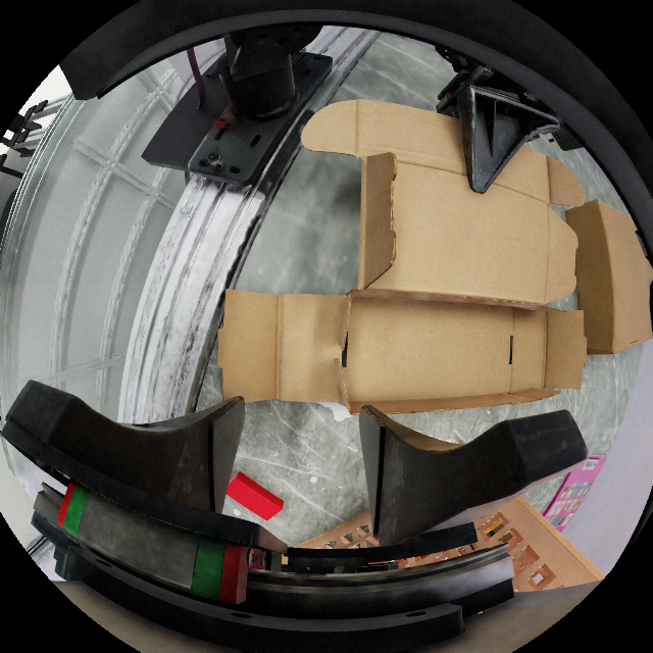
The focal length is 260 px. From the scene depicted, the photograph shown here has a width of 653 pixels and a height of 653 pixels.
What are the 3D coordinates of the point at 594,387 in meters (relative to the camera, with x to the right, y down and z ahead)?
(0.403, 0.091, 0.231)

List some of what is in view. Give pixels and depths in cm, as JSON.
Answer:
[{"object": "open brown cardboard box", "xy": [500, 230], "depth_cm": 15.6}, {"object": "small red block", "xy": [264, 508], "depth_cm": 21.4}]

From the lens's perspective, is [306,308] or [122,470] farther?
[306,308]

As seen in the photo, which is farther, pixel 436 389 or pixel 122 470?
pixel 436 389

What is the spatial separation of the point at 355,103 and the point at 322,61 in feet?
0.479

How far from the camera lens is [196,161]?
0.184 meters

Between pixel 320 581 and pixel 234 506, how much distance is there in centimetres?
28.9

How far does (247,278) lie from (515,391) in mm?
292

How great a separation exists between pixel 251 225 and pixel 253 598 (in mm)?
240

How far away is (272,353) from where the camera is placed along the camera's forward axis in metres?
0.208

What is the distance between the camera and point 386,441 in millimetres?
97

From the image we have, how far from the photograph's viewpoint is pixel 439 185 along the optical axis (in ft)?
0.492

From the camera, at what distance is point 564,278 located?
16.3 centimetres

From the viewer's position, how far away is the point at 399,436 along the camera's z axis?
0.281ft

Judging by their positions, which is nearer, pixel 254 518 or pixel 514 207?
pixel 514 207

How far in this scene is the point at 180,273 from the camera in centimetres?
21.5

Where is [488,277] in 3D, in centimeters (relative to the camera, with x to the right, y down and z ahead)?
(12.1, -3.7, 16.5)

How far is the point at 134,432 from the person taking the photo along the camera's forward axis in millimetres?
48
